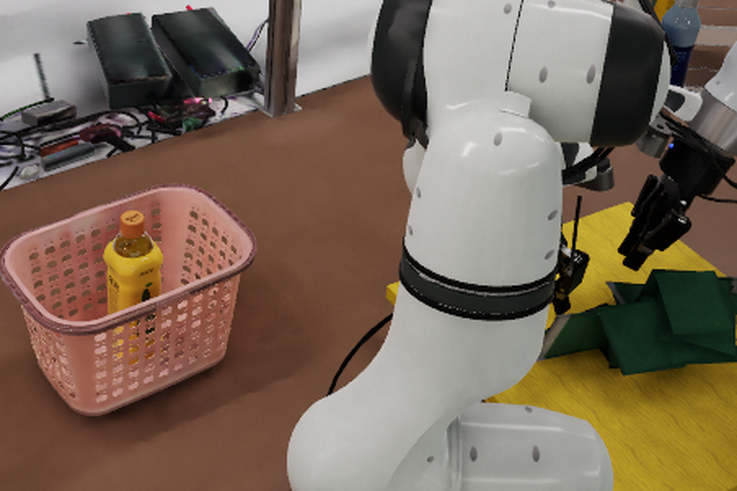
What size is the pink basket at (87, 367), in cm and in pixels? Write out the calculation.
Actual size ≈ 29.4 cm
Opposite edges: (31, 337), (255, 241)
Apparent size = √((255 − 31)² + (337 − 241)²) = 244 px
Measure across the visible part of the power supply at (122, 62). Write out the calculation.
Actual size ≈ 11.7 cm
Opposite edges: (96, 71), (159, 50)
Apparent size = √((159 − 96)² + (71 − 50)²) = 66 px
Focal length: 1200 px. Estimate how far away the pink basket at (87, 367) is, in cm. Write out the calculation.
Depth = focal length × actual size / apparent size = 1200 × 29.4 / 244 = 144.6 cm
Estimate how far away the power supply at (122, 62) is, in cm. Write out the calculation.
Depth = focal length × actual size / apparent size = 1200 × 11.7 / 66 = 212.7 cm
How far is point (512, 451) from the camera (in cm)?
91.5
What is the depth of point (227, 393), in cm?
151.0
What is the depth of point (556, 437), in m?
0.925
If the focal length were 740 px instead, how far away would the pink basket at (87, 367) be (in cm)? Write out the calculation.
Depth = focal length × actual size / apparent size = 740 × 29.4 / 244 = 89.2 cm
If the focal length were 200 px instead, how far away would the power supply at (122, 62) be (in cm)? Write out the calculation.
Depth = focal length × actual size / apparent size = 200 × 11.7 / 66 = 35.5 cm
